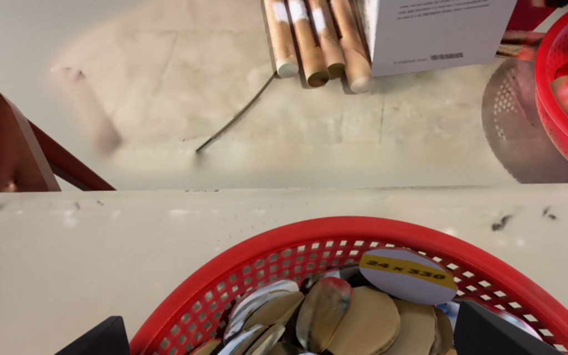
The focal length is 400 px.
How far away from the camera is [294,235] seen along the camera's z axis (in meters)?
0.25

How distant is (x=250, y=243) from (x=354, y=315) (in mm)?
78

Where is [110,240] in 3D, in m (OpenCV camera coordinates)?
(-0.163, 0.059, 0.380)

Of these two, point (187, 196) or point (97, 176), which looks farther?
point (97, 176)

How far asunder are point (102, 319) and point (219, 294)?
5.94 inches

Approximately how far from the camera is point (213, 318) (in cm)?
27.3

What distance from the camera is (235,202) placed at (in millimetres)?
379

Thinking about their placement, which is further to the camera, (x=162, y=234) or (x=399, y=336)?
(x=162, y=234)

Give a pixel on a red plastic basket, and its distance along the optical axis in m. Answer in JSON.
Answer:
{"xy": [273, 238], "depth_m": 0.251}

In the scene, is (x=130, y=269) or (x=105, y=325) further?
(x=130, y=269)

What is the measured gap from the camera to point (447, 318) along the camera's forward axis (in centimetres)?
23.7

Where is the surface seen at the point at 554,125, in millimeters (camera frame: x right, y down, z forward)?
(465, -90, 695)

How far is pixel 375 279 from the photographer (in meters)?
0.25

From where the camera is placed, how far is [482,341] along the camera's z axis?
0.311 feet

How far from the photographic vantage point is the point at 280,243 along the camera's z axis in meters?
0.25

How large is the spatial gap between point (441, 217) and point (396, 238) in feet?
0.41

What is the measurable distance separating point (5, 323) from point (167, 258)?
153 mm

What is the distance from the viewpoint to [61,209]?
403 millimetres
